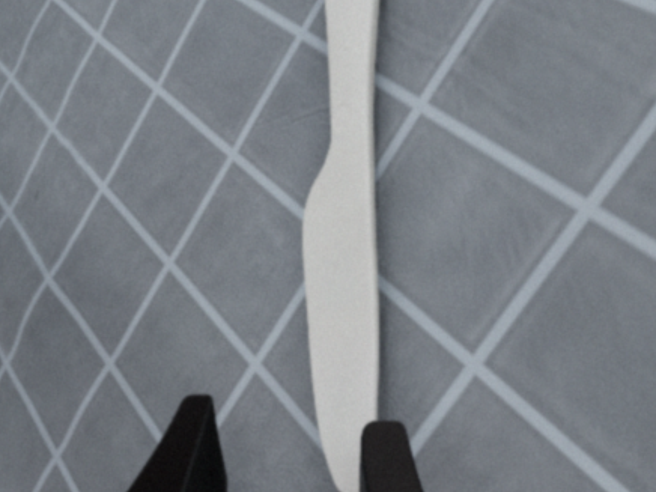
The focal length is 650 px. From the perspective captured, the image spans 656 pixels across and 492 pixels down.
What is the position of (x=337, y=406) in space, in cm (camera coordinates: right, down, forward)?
(0.2, 3.7, 14.5)

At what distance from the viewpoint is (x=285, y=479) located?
0.15 m

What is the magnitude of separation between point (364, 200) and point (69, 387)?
0.13m

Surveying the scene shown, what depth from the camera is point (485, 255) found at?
13.4cm

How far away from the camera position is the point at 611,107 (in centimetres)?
12.4

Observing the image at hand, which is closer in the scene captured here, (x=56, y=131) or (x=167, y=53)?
(x=167, y=53)

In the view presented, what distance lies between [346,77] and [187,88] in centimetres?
6.8

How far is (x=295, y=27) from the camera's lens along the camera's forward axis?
0.595 feet

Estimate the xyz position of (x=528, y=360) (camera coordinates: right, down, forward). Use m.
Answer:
(0.039, 0.022, 0.125)

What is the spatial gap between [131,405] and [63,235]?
7.3 cm

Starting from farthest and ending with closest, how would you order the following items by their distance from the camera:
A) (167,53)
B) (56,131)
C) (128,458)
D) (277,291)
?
(56,131)
(167,53)
(128,458)
(277,291)

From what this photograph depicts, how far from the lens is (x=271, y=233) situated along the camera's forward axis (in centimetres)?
17.3

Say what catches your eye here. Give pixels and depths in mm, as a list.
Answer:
- white plastic knife (345, 199): 154 mm

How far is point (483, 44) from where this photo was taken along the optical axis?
0.473ft

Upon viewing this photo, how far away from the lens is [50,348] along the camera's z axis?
0.22 m

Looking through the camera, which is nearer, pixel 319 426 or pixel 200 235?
pixel 319 426

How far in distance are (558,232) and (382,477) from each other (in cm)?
6.4

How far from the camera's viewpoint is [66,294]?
0.22m
